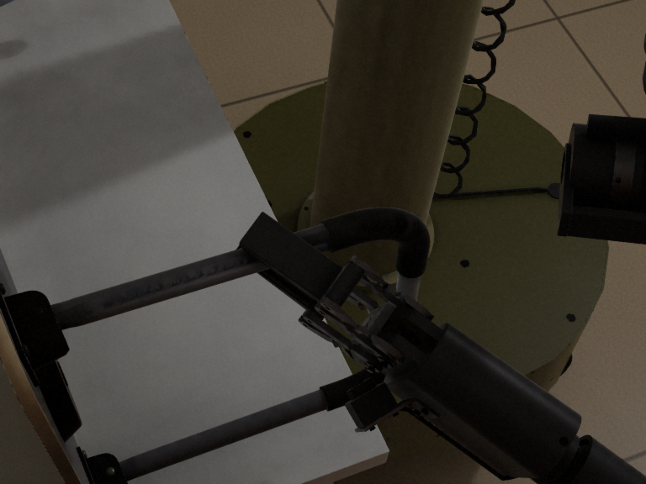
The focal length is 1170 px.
**Question:** Now determine: point x=454, y=17 or the folding lap table at x=42, y=396, which is farther from the camera?
**Answer:** point x=454, y=17

**Question:** In this picture, how far from the camera is point x=475, y=12?
**Answer:** 48.2 inches

**Question:** I'd like the distance from the camera to point x=445, y=429.
**Answer:** 28.0 inches

**Question:** what is distance of point x=561, y=432 to the camera
**Answer:** 25.5 inches

**Question:** Depth-wise, which is further back, point x=431, y=399 or point x=539, y=153?
**Answer:** point x=539, y=153

**Question:** Is distance camera to point x=599, y=274 smaller than 40 inches? Yes or no?
**Answer:** no

